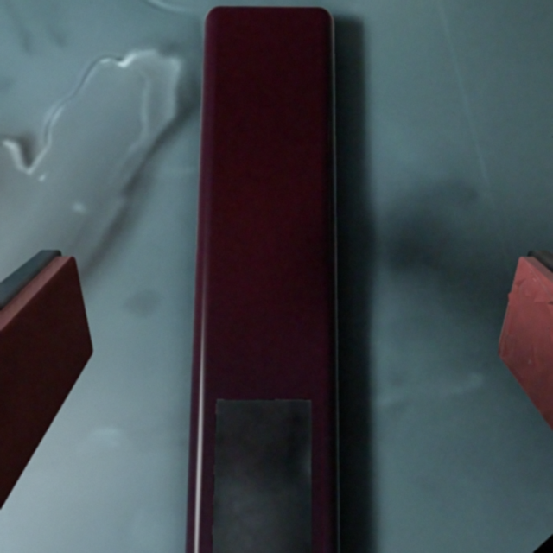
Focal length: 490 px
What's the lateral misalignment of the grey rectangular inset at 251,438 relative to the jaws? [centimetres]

left: 1.1 cm

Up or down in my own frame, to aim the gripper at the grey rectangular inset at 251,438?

down

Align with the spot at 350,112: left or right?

right

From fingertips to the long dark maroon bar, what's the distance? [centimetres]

6.1 cm

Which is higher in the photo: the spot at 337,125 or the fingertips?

the spot at 337,125

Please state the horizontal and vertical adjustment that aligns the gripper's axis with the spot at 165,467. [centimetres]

left: 4.0 cm / down: 8.2 cm

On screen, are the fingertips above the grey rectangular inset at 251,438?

yes

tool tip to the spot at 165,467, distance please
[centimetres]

9.9 cm

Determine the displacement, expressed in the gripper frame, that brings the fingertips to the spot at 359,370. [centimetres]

right: 2.5 cm / down: 5.6 cm / forward: 5.6 cm

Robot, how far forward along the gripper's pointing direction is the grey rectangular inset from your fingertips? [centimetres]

2.9 cm

